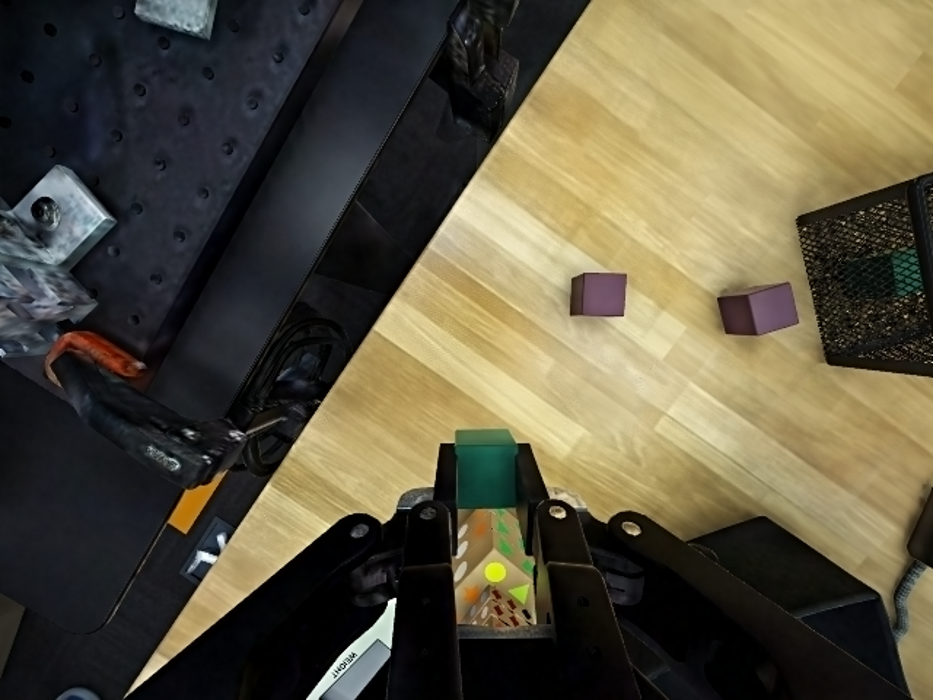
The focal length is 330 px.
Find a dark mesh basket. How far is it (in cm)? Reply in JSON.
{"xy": [917, 219], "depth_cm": 15.8}
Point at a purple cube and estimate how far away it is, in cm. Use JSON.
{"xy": [779, 302], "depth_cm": 19.5}
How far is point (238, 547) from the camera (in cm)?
24.3
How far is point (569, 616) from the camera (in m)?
0.063
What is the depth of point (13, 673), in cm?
106.8
